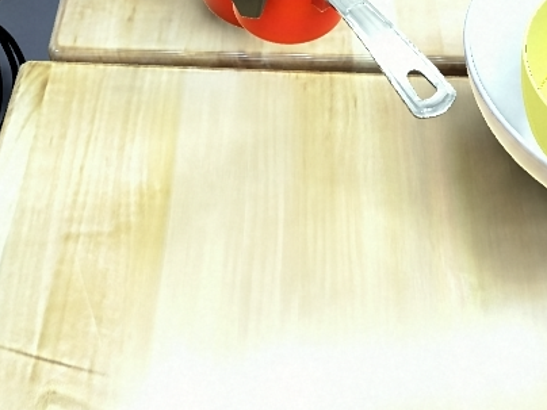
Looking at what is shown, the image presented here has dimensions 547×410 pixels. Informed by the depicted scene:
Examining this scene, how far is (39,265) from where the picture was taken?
367mm

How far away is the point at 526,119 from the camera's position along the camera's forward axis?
40.0cm

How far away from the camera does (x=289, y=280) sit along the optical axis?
36.8cm

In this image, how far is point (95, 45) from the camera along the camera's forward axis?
45.2 centimetres

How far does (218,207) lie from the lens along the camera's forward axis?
39.0cm

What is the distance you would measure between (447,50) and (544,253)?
0.140 m

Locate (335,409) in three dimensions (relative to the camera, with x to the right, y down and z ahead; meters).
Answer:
(0.026, 0.087, 0.333)

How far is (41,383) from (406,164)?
0.690ft

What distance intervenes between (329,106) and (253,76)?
0.155 ft

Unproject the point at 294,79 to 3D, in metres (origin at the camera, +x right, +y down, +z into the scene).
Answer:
(0.011, -0.071, 0.441)

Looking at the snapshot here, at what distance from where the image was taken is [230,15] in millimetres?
457

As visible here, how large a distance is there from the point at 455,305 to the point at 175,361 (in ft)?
0.429

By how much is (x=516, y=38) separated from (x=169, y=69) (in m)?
0.187

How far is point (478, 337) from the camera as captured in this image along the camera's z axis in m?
0.355

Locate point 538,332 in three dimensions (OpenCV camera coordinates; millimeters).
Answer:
(119, 57, 357)

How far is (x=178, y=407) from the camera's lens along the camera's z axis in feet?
1.085

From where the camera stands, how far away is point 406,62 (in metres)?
0.299
